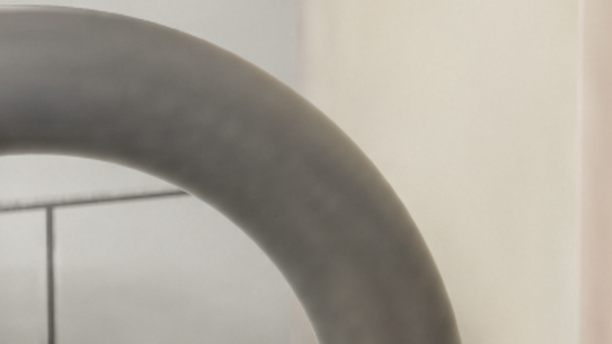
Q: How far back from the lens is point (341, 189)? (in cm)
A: It's roughly 30 cm from the lens.
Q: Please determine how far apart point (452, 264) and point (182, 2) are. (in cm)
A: 6 cm or so.
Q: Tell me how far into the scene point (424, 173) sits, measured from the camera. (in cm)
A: It's roughly 35 cm from the lens.
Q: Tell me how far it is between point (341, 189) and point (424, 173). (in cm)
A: ~5 cm
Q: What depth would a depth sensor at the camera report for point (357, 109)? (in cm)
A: Depth: 36 cm.
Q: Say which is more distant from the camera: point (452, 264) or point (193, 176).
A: Farther: point (452, 264)
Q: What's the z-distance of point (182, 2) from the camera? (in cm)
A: The camera is 36 cm from point (182, 2).
